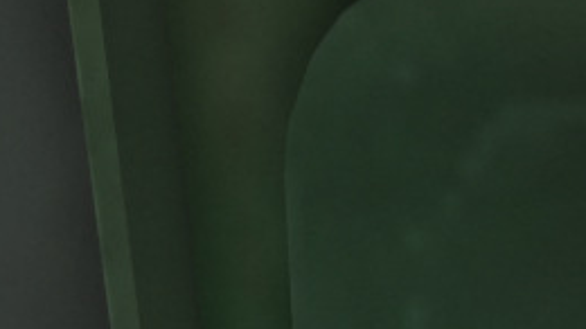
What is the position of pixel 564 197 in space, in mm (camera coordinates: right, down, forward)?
(23, 3, 111)

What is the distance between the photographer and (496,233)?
112 mm

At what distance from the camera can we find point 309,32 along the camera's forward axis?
130 mm

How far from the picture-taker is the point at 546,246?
112 millimetres

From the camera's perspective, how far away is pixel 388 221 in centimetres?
11.4

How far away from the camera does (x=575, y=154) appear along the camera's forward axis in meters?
0.109

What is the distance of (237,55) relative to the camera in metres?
0.132

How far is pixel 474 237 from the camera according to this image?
0.113 m

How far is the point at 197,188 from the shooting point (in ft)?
0.445

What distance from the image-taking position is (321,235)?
0.116 metres

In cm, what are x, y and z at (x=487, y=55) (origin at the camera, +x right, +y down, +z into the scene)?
(1.6, -0.9, 10.8)

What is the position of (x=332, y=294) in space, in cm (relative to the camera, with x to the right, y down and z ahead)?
(0.3, 1.1, 11.8)
